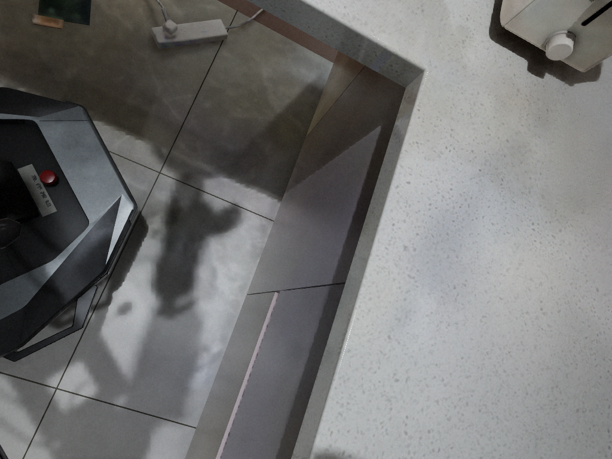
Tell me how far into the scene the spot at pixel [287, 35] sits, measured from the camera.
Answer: about 136.0 centimeters
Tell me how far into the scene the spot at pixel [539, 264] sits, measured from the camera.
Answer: about 44.1 centimeters
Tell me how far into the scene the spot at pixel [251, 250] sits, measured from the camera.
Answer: about 119.8 centimeters
